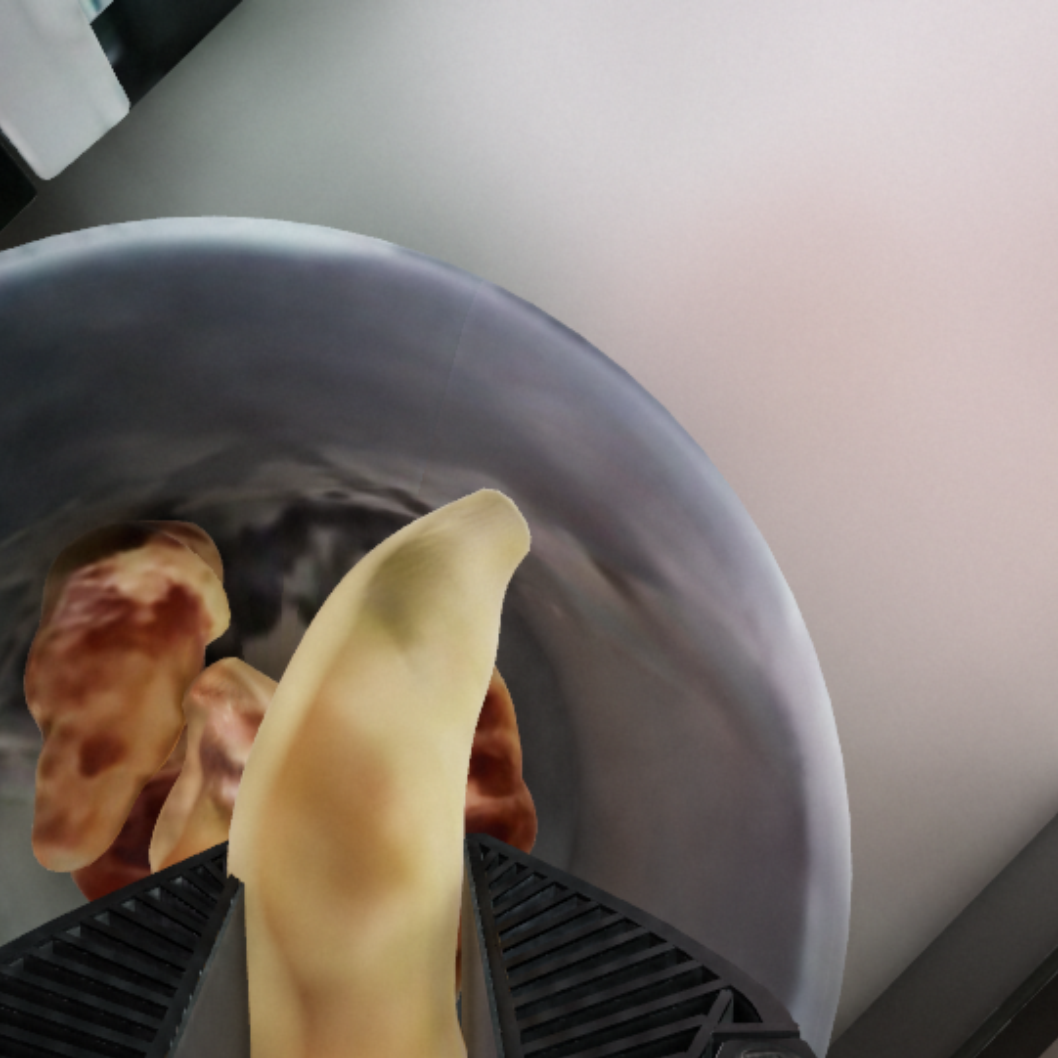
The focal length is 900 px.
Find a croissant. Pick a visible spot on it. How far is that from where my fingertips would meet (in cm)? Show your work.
Where the fingertips would meet: pixel (363, 932), depth: about 11.6 cm
Croissant: pixel (110, 669), depth: about 21.0 cm
Ahead = object depth - fingertip depth = 21.0 - 11.6 = 9.4 cm
Right of the fingertips: about -6.4 cm
Down from the fingertips: about -2.9 cm
Straight-line distance = sqrt(ahead^2 + right^2 + down^2) = sqrt(9.4^2 + (-6.4)^2 + (-2.9)^2) = 11.7 cm
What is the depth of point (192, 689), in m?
0.21
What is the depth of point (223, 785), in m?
0.20
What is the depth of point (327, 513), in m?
0.27
